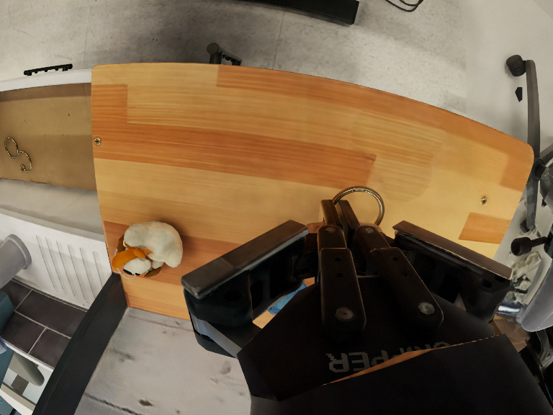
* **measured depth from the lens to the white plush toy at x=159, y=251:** 20 centimeters.
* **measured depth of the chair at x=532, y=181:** 62 centimeters.
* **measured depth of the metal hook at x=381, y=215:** 17 centimeters.
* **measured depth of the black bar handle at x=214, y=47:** 28 centimeters.
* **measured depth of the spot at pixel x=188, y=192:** 21 centimeters.
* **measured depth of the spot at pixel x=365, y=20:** 60 centimeters.
